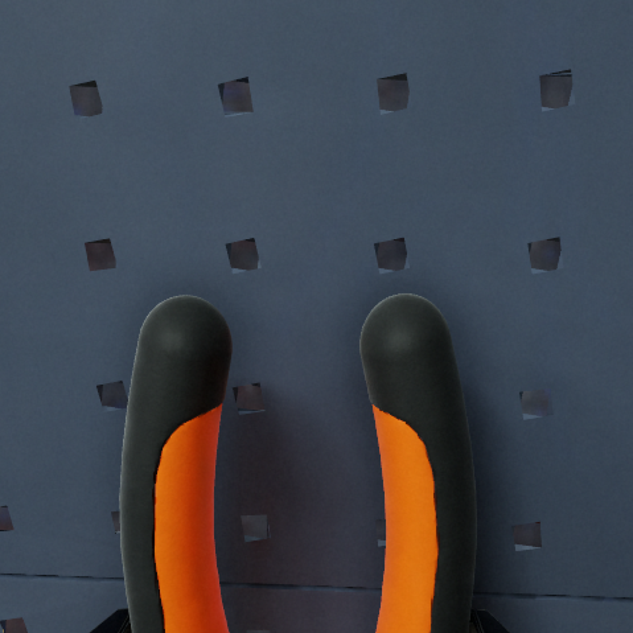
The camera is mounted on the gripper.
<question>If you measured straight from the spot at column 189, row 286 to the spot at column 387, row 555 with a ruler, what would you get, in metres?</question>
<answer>approx. 0.055 metres</answer>
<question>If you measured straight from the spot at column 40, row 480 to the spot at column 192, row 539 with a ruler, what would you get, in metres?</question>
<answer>approx. 0.047 metres</answer>
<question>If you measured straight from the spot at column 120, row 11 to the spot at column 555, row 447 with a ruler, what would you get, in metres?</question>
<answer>approx. 0.097 metres</answer>
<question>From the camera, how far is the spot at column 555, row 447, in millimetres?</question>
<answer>approx. 129 millimetres</answer>
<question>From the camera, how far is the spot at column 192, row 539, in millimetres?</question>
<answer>approx. 108 millimetres</answer>
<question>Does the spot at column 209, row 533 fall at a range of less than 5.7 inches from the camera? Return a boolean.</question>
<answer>true</answer>
